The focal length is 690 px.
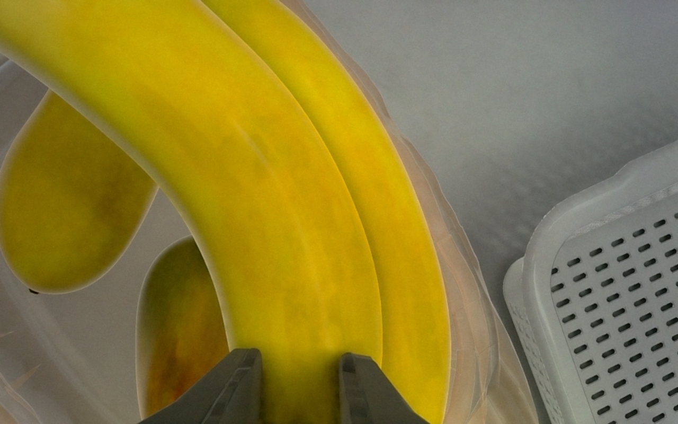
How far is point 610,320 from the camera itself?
40.8cm

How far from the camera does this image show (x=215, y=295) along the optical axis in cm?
30.4

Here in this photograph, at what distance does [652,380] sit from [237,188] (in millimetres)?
355

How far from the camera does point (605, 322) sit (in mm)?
408

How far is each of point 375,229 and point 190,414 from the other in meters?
0.09

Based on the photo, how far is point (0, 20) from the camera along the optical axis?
14.0 cm

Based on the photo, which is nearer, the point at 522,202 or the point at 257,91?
the point at 257,91

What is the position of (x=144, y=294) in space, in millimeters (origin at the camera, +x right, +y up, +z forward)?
(-89, -38, 315)

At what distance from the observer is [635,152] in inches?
16.89

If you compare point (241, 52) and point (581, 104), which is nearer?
point (241, 52)

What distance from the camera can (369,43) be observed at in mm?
394

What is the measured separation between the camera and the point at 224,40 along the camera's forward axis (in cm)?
15.0

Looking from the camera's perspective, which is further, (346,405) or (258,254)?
(258,254)

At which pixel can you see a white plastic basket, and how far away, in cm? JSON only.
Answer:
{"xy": [526, 285], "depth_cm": 28.9}

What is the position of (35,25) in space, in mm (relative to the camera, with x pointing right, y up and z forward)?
(-61, 38, 139)

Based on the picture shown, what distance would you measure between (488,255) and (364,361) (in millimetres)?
280

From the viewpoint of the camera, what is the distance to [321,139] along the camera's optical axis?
0.16m

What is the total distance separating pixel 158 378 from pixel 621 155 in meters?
0.30
